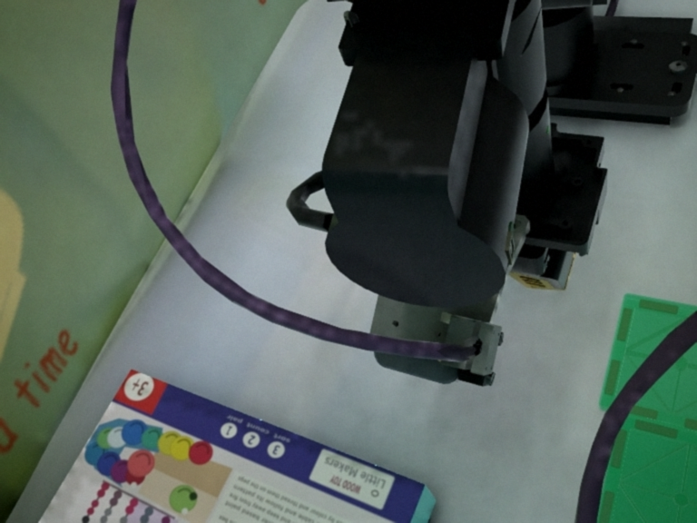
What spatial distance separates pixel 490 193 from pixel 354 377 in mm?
268

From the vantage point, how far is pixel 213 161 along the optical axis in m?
0.599

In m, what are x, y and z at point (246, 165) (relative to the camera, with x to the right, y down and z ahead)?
(-0.086, -0.080, 0.584)

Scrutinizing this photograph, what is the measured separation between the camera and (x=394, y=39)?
20.8 centimetres

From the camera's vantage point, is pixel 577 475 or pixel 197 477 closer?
pixel 577 475

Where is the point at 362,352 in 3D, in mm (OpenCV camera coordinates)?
(9, 60, 457)

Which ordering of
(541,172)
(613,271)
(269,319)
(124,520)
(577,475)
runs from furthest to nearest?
(613,271) > (124,520) > (577,475) > (541,172) > (269,319)

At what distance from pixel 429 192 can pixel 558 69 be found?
345 millimetres

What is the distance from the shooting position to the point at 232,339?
0.493m

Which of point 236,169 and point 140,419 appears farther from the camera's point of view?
point 236,169

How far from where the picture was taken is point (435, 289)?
226 mm

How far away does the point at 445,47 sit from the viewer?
0.199 meters

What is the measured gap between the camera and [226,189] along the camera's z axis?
1.889 ft

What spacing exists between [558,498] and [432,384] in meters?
0.098

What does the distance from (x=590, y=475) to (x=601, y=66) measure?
381mm

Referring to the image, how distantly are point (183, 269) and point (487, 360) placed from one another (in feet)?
1.087

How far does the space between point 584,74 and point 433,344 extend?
0.314 meters

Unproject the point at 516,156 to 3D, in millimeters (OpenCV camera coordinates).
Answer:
(53, -33, 217)

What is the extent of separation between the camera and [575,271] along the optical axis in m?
0.445

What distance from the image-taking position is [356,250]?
0.216m

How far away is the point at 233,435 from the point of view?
415mm

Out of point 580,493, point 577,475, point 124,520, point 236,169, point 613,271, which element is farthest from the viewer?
point 236,169

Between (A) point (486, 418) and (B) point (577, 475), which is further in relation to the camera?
(A) point (486, 418)
